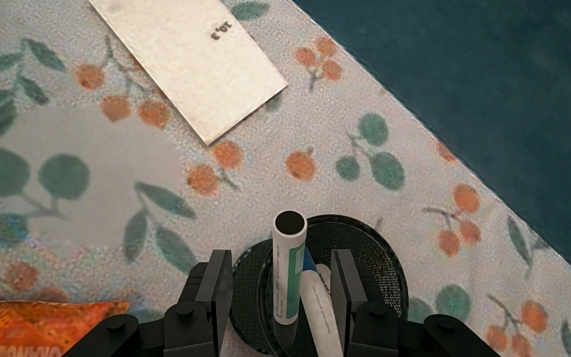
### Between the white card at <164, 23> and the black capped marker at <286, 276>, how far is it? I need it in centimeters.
23.1

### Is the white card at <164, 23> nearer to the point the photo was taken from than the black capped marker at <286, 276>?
no

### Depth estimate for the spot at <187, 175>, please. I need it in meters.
0.319

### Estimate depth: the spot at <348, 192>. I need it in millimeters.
360

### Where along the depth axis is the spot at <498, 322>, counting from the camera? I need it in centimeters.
37.7

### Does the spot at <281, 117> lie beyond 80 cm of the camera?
no

